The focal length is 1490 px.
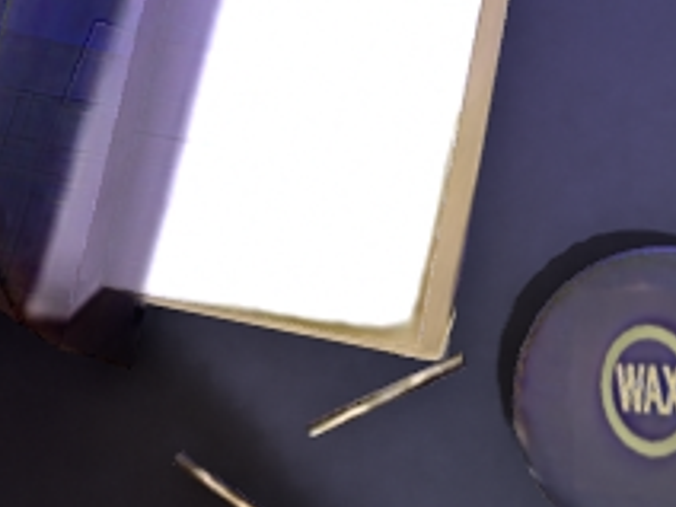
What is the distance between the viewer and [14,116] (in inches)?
12.20

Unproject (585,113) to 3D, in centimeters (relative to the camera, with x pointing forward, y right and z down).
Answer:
(29.9, 5.0, -2.8)

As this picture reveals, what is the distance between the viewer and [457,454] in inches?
11.57

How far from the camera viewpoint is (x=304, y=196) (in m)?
0.295

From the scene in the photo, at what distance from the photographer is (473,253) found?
301mm

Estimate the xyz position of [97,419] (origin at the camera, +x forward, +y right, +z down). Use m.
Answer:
(0.323, -0.050, 0.034)

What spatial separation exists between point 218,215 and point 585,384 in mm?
84

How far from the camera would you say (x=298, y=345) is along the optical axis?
311mm

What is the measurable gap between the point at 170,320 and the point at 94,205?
3.5cm

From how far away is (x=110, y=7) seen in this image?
1.012ft

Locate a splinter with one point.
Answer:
(192, 470)

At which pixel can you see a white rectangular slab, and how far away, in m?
(342, 167), 0.294 m

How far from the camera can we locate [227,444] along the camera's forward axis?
311mm

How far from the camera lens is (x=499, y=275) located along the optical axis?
29.9cm
